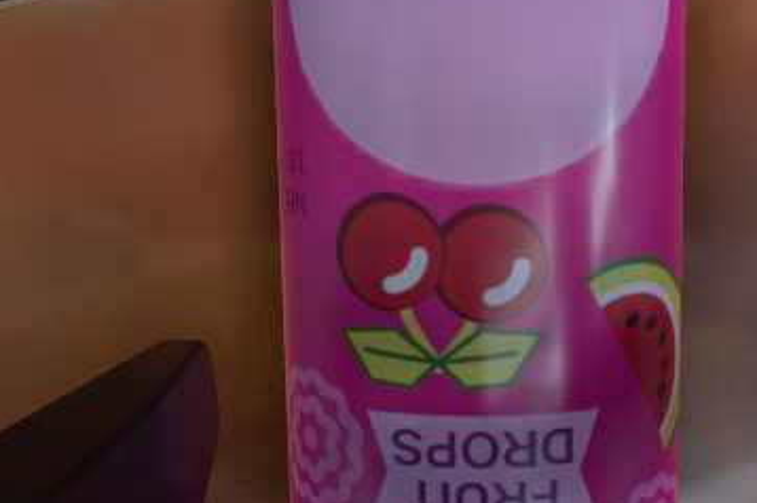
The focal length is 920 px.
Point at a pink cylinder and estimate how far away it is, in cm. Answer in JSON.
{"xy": [540, 216], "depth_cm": 8.2}
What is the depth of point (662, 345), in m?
0.089
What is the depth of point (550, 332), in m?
0.083
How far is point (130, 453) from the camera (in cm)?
6.3
